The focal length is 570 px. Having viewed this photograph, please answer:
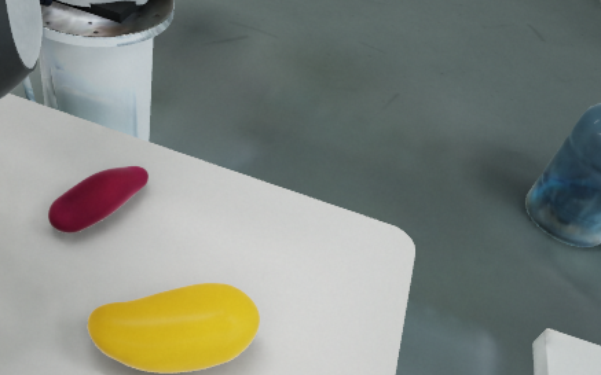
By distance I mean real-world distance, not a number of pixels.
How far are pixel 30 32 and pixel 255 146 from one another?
1.559 meters

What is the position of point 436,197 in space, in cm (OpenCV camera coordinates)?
(43.2, 3.2, 186.3)

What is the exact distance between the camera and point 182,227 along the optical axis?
561 millimetres

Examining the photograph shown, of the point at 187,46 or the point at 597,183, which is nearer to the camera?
the point at 597,183

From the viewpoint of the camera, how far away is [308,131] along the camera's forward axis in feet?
6.481

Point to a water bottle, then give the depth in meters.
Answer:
(587, 166), 1.676 meters

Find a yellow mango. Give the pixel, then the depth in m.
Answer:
[132,328], 0.416 m

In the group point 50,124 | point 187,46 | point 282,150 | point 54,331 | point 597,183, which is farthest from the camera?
point 187,46

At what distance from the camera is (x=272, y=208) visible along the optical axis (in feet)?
1.991

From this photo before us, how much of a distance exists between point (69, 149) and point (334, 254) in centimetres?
30.7

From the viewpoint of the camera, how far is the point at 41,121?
2.060 ft

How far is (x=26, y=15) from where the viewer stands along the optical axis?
0.293m

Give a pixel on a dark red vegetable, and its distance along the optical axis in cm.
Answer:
(91, 205), 51.3 cm

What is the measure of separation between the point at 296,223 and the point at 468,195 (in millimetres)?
1413

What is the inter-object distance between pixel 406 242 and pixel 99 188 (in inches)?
12.48

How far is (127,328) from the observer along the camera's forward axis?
41.6 cm

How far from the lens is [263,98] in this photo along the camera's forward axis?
2.061m

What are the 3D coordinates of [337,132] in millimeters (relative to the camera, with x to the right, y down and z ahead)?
(127, -190, 2004)

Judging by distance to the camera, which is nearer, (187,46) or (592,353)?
(592,353)

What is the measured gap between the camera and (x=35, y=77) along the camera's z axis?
1877 mm
